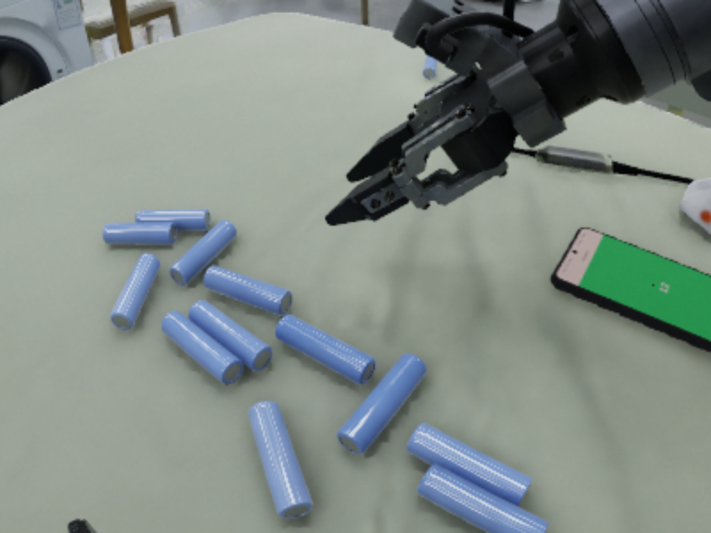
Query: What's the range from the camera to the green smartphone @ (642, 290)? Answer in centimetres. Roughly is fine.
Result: About 33 centimetres
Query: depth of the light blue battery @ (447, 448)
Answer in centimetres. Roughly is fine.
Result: About 24 centimetres
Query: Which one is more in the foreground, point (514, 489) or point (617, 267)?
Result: Point (514, 489)
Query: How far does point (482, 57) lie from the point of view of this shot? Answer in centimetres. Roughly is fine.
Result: About 23 centimetres
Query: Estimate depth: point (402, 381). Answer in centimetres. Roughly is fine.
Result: About 28 centimetres
